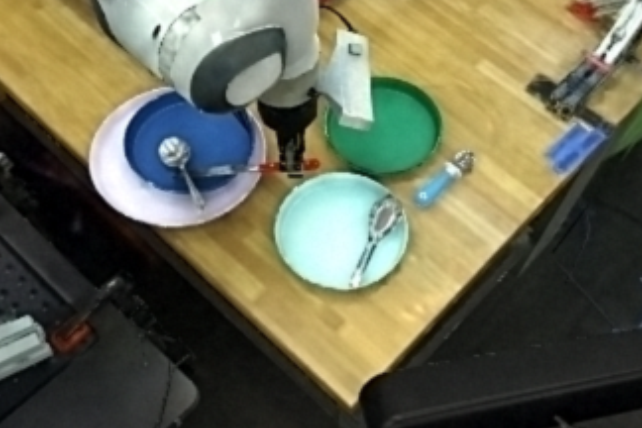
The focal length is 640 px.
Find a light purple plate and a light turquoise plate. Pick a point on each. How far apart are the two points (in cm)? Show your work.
Light purple plate: at (167, 213), depth ≈ 90.4 cm
Light turquoise plate: at (318, 228), depth ≈ 91.7 cm
Gap across the image ≈ 21.1 cm
Depth gap = 91.7 - 90.4 = 1.3 cm
Distance = √(gap across the image² + depth gap²) = √(21.1² + 1.3²) = 21.1 cm
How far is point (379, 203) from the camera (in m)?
0.923
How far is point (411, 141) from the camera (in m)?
1.002
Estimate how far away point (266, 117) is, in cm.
77.3
